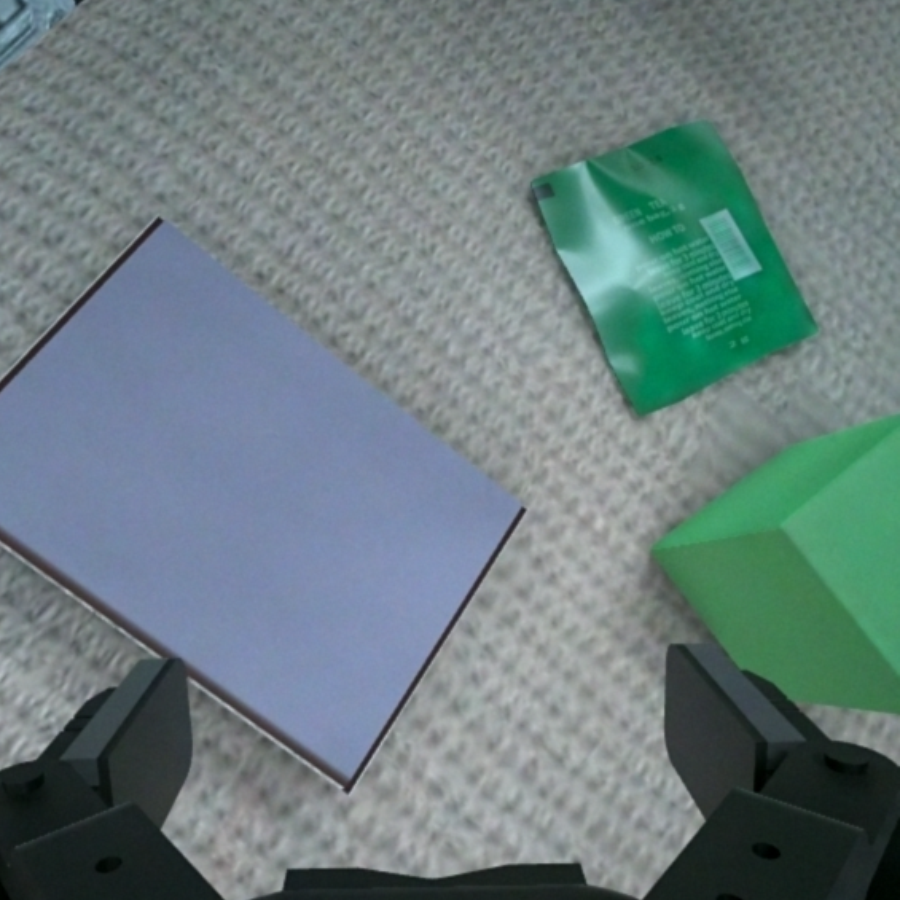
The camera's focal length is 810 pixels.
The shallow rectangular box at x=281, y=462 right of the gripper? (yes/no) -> no
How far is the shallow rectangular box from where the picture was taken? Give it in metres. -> 0.216
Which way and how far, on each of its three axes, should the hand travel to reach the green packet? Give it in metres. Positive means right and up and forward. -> +0.089, +0.081, +0.169
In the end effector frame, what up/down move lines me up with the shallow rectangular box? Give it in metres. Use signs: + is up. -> +0.030
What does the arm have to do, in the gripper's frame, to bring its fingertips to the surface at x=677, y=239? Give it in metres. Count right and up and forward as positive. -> +0.097, +0.097, +0.176
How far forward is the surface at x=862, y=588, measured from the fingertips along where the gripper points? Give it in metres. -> 0.080
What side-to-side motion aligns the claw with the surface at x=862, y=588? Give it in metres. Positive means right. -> +0.125
